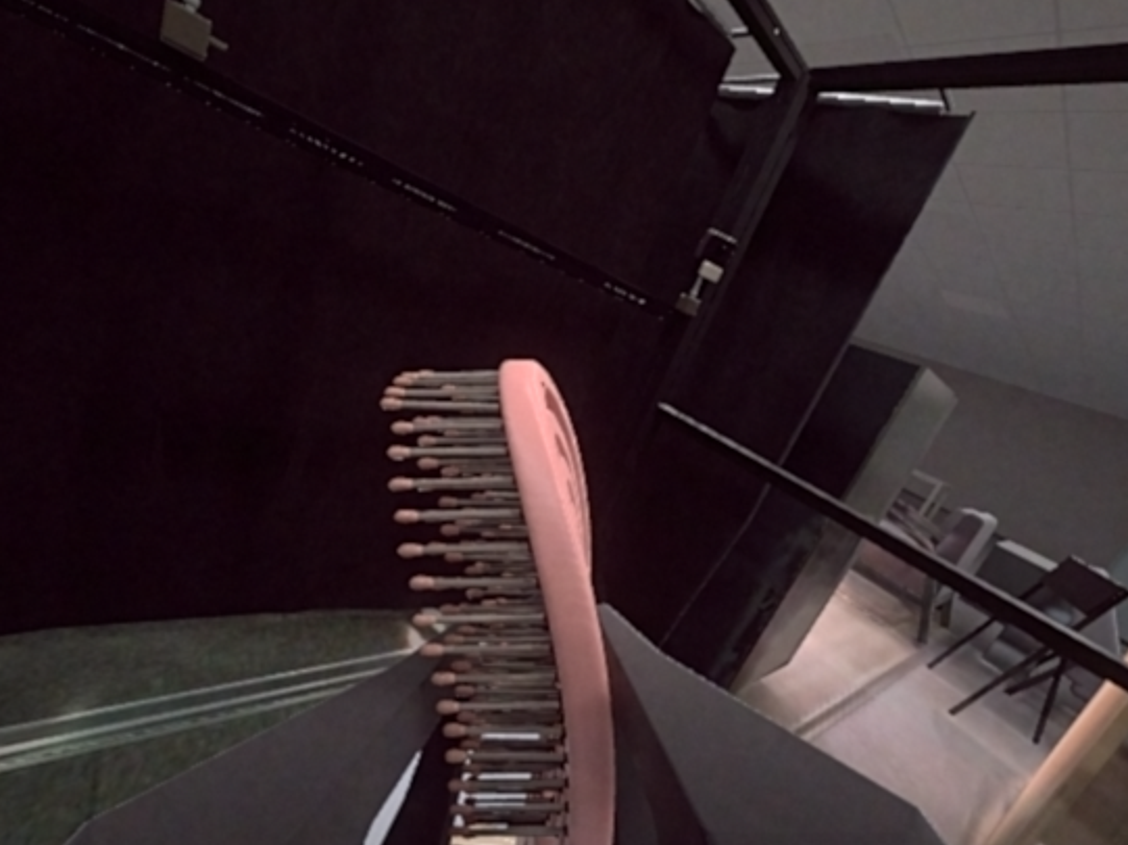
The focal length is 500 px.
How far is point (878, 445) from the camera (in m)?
1.257
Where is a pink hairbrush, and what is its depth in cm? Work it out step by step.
Position in the image: (578, 693)
Edge pixels: (425, 656), (600, 637)
Span in the image = sqrt((600 - 425)^2 + (656 - 637)^2) = 176 px
Actual span ≈ 2.4 cm
Distance = focal length * actual span / span in the image = 500 * 2.4 / 176 = 6.8 cm
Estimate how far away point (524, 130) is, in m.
0.947
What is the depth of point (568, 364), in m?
1.240
